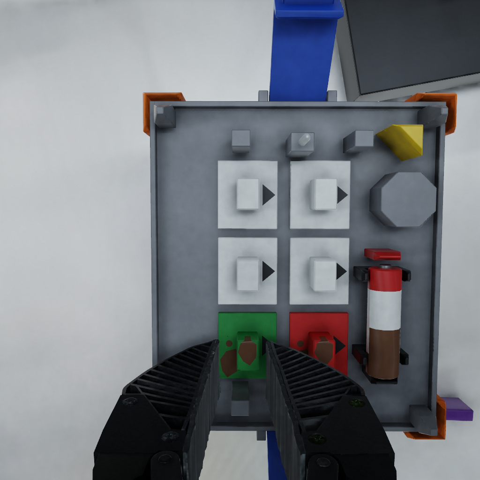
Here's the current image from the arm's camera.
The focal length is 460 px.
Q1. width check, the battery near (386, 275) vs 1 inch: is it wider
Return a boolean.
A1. false

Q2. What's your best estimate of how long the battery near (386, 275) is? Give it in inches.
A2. about 2.0 inches

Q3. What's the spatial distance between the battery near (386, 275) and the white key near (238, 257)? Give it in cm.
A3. about 6.6 centimeters

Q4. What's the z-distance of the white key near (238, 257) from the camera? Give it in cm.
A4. about 21.7 centimeters

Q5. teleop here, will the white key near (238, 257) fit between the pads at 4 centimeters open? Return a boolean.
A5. true

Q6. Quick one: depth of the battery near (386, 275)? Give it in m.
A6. about 0.200 meters

